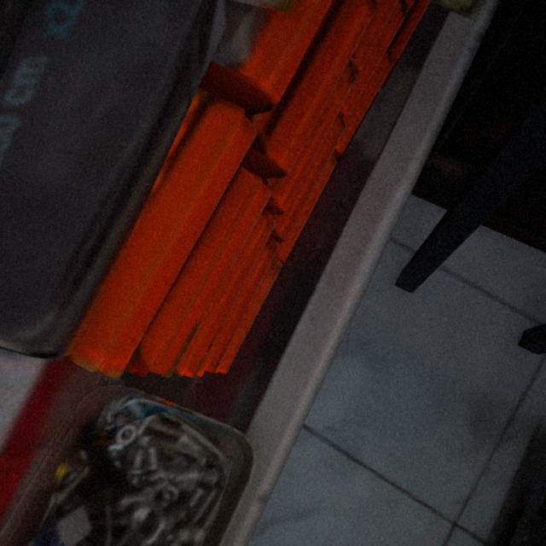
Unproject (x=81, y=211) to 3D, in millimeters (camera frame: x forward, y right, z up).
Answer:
(118, -40, 13)

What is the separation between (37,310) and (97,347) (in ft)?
0.048

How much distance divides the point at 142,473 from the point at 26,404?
0.230 ft

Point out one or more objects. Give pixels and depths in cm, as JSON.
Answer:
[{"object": "orange box", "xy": [177, 199], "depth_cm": 12.8}]

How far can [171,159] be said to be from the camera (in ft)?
0.427

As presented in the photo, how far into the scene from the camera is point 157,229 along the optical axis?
0.415 feet

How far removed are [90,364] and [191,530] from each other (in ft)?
0.672

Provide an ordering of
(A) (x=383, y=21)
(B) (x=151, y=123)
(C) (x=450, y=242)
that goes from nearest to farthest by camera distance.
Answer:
(B) (x=151, y=123)
(A) (x=383, y=21)
(C) (x=450, y=242)

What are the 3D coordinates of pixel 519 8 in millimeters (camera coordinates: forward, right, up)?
(413, 181, 195)

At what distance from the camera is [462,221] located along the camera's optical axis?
804mm

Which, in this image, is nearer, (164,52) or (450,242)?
(164,52)

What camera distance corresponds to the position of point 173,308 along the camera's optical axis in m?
0.164

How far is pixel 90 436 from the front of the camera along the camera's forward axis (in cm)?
30.3

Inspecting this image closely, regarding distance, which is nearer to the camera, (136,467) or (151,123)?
(151,123)

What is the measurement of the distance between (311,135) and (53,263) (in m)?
0.131

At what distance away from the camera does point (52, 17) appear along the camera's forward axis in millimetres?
124

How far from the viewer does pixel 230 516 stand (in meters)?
0.276

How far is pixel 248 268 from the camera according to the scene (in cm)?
21.9
